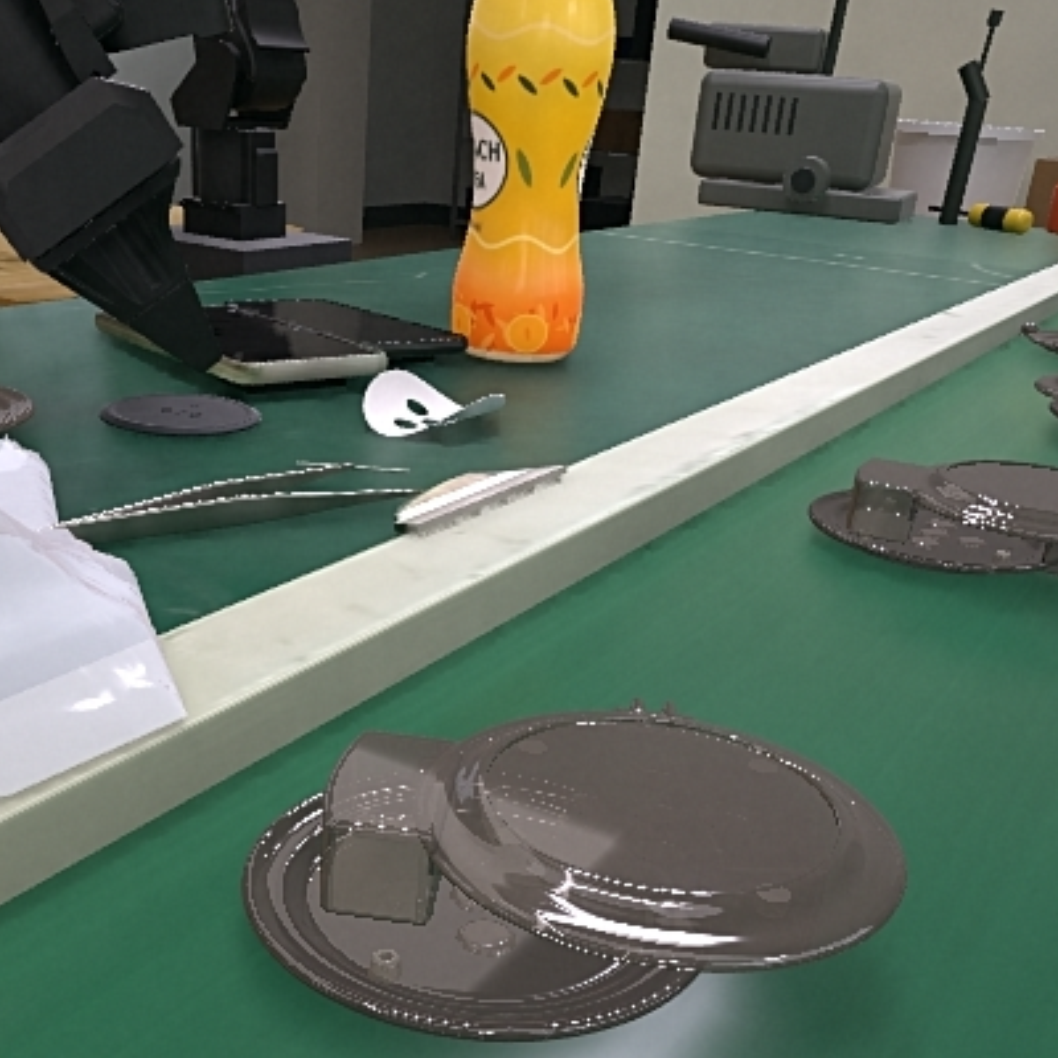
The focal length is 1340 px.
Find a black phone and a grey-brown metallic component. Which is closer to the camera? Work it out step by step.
Black phone: at (257, 350), depth ≈ 60.9 cm
Grey-brown metallic component: at (562, 818), depth ≈ 24.3 cm
Compare the depths: 24.3 < 60.9
Closer to the camera: grey-brown metallic component
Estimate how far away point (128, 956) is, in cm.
24.5
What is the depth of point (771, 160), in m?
1.59
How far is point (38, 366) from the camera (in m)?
0.62
